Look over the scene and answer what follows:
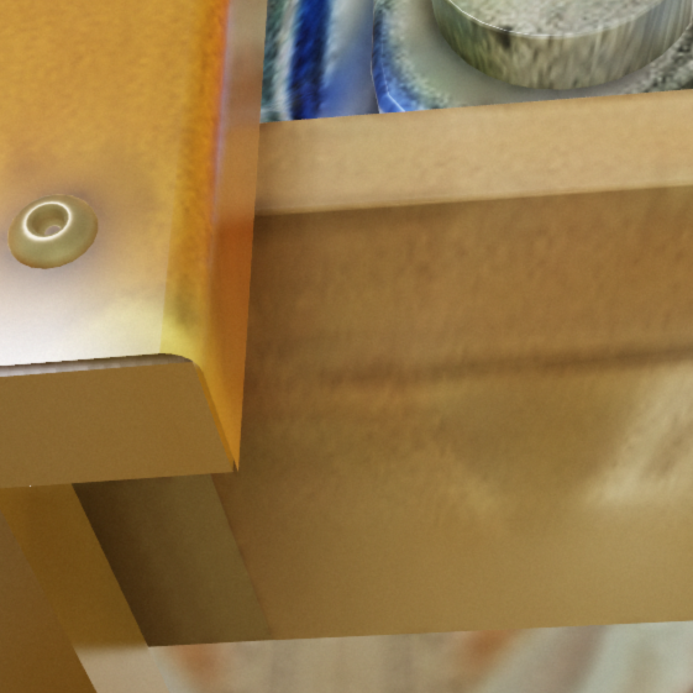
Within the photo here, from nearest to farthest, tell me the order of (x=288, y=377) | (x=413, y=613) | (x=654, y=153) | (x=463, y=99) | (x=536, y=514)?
(x=654, y=153), (x=288, y=377), (x=536, y=514), (x=413, y=613), (x=463, y=99)

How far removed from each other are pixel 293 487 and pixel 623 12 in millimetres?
92

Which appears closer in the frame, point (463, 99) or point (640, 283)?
point (640, 283)

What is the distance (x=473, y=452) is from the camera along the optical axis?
0.28 metres

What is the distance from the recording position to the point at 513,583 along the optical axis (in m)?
0.31

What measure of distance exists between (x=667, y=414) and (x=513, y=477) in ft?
0.08

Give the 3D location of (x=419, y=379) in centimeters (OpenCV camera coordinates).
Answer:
(0.9, 0.4, 27.0)

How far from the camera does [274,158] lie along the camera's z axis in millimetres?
250

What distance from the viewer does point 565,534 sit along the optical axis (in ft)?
0.98

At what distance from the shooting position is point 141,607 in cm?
31.8

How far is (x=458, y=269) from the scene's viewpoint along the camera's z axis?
0.25 meters

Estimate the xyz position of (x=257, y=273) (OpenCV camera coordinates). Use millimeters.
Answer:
(-10, -8, 254)

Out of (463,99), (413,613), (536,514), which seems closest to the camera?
(536,514)

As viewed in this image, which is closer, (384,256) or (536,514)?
(384,256)

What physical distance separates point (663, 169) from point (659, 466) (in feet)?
0.18

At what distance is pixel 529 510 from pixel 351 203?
6.6 cm

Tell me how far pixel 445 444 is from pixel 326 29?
119 millimetres

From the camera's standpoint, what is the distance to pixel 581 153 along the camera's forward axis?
9.58 inches

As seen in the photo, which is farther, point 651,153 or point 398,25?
point 398,25

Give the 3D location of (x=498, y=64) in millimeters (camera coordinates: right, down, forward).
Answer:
(23, -43, 337)

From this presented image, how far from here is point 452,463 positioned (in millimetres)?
285

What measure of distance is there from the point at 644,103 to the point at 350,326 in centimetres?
4.4

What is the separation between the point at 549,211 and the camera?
0.798 ft
